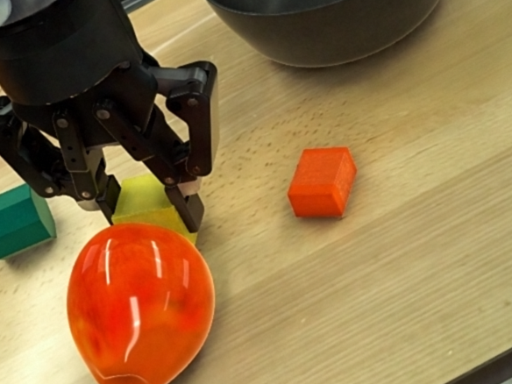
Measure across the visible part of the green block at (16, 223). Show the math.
Real size ≈ 3.8 cm
Opposite edges: (3, 192), (27, 249)
Size in the image = √((27 - 3)² + (249 - 192)²) = 62 px
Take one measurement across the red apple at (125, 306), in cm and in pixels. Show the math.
Real size ≈ 7.5 cm
Opposite edges: (67, 290), (209, 329)
Size in the image = √((209 - 67)² + (329 - 290)²) = 147 px
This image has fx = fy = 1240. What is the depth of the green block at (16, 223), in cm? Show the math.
Depth = focal length · real size / size in the image = 1240 · 3.8 / 62 = 76.0 cm
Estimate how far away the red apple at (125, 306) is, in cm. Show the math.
Depth = focal length · real size / size in the image = 1240 · 7.5 / 147 = 63.3 cm
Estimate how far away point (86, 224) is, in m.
0.77
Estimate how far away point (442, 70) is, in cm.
74.8
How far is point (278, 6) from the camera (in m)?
0.85
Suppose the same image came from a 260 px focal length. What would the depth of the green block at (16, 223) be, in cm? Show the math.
Depth = focal length · real size / size in the image = 260 · 3.8 / 62 = 15.9 cm
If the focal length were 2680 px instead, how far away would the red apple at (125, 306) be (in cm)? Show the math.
Depth = focal length · real size / size in the image = 2680 · 7.5 / 147 = 136.7 cm
